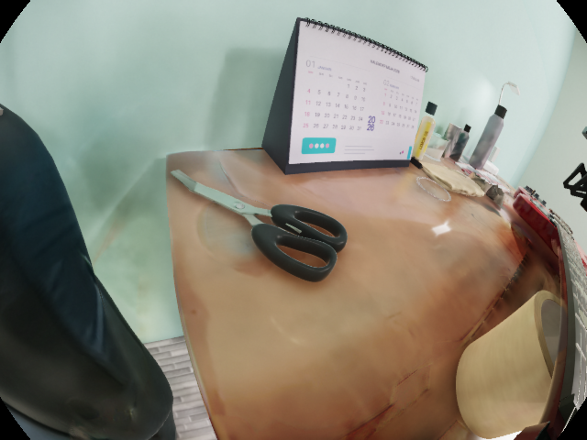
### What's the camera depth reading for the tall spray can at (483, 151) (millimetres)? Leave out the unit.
517

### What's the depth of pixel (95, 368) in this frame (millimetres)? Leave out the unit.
126

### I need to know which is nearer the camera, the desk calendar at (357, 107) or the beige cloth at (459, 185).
desk calendar

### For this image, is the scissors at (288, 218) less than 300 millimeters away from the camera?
Yes

